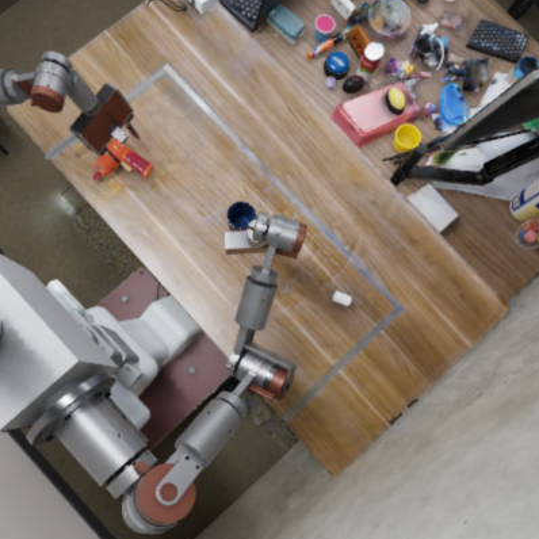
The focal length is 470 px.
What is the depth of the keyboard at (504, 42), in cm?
160.1
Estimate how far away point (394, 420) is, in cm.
137.4
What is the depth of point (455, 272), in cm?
144.0
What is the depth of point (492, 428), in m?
0.901
